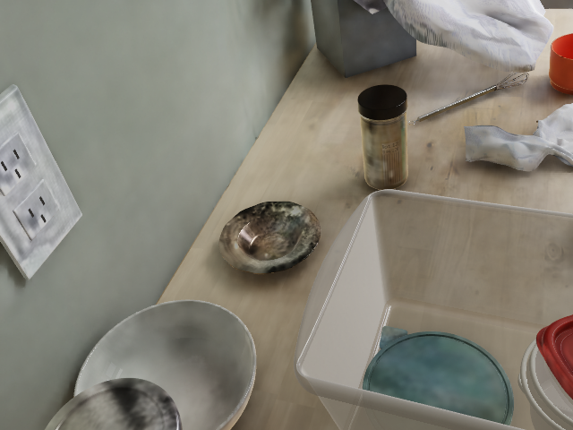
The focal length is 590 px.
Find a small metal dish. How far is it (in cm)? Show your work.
Position in the image: (253, 230)
Endpoints: (219, 237), (320, 237)
Size in pixels = 320 − 219 = 101 px
Actual size ≈ 10.4 cm
Depth = focal length × actual size / size in pixels = 590 × 10.4 / 101 = 60.8 cm
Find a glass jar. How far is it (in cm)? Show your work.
Position in the image: (376, 136)
Endpoints: (362, 150), (407, 148)
Size in pixels = √((407 − 362)² + (150 − 148)²) = 45 px
Actual size ≈ 4.6 cm
Depth = focal length × actual size / size in pixels = 590 × 4.6 / 45 = 60.3 cm
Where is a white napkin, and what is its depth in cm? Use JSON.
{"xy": [481, 144], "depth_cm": 64.7}
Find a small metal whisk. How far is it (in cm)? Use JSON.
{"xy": [481, 92], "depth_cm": 75.0}
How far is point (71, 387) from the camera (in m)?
0.478
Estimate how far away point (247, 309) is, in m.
0.557
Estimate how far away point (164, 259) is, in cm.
59.2
